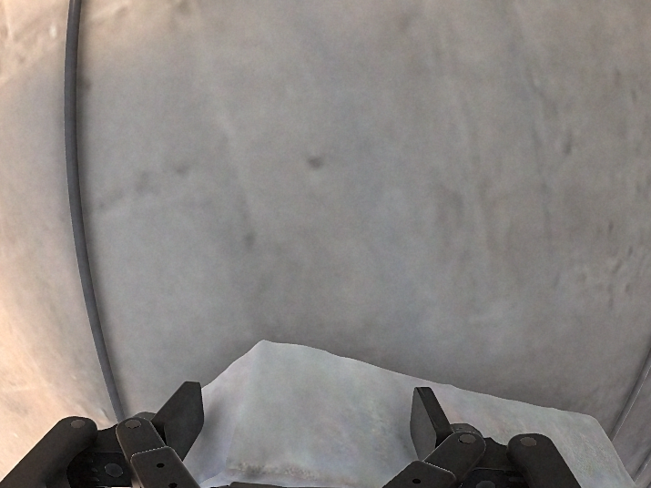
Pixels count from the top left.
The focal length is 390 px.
I want to know how far the long dark grey strand located at x=81, y=244 is from the camera. I need it in millimetres. Leave out the unit. 188
nearer the camera? the point at x=72, y=16 or the point at x=112, y=472 point at x=112, y=472
i need the depth for the point at x=287, y=454
I need it in millimetres. Leave out the unit. 113
the depth at the point at x=301, y=350 (millimetres)? Leave out the unit. 167
what is distance of the point at x=256, y=474 to the camera
I need it in millimetres. Leave out the unit. 107
Give me the range from the camera to the point at x=442, y=435. I need it in millimetres. Leave out the unit. 105
Please determine how far apart the long dark grey strand located at x=81, y=244 and the point at x=72, y=16 are. I need it in millimetres. Leave out the unit. 126
What's the range from the camera to the point at x=486, y=415 (millimetres)? Leave out the unit. 169
